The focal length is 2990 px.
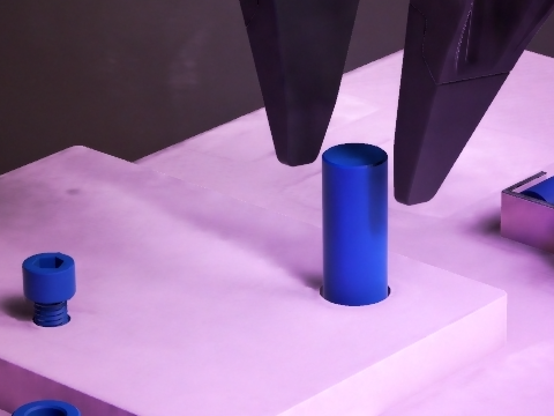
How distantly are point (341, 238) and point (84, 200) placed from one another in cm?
9.5

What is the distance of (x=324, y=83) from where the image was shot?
726mm

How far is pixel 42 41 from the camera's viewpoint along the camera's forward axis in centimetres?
95.5

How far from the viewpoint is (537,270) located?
772 mm

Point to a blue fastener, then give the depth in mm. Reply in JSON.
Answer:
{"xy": [51, 281], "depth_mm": 707}

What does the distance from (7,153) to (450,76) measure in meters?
0.220

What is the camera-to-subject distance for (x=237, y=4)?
98.5 centimetres

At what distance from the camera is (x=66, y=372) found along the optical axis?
0.691m

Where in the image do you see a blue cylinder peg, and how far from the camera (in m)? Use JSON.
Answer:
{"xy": [346, 238], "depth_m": 0.716}

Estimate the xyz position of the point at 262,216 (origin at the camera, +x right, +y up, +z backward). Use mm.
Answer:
(-4, -2, -772)

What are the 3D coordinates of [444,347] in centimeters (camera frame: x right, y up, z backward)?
(4.0, -3.3, -71.2)

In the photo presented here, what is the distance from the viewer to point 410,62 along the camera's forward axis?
0.685m

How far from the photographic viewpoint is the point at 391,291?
729 millimetres

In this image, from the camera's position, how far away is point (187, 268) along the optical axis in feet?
2.438

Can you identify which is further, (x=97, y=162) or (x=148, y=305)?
(x=97, y=162)

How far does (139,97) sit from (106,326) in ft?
0.671

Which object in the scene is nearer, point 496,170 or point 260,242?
point 260,242

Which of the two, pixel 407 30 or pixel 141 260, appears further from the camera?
pixel 141 260

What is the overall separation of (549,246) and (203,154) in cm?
11.6
